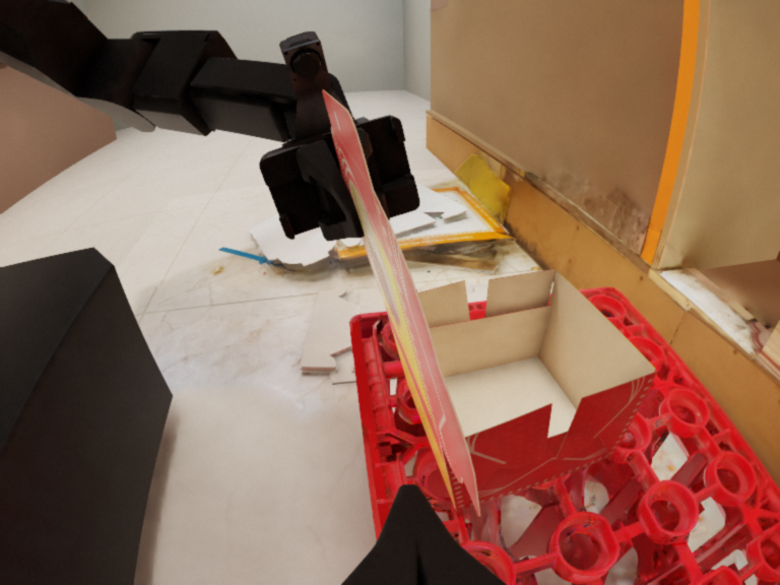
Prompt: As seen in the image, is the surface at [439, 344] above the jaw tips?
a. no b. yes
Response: b.

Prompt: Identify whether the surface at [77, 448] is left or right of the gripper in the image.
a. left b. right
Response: a.

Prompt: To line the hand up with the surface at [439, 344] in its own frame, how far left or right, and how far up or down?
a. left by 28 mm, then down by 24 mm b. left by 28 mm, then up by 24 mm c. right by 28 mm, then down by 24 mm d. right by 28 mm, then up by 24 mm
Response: c.

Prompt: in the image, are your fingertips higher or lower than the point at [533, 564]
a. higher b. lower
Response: a.

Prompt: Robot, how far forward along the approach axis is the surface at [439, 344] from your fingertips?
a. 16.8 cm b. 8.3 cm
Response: a.

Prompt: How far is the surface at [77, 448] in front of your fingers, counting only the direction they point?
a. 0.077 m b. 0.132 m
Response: b.

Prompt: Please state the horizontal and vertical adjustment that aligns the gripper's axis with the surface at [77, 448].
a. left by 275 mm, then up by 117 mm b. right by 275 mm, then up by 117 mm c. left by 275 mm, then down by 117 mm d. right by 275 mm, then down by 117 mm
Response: c.

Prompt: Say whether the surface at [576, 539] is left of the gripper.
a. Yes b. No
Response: b.

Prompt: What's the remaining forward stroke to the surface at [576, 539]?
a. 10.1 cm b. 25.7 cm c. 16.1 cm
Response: a.

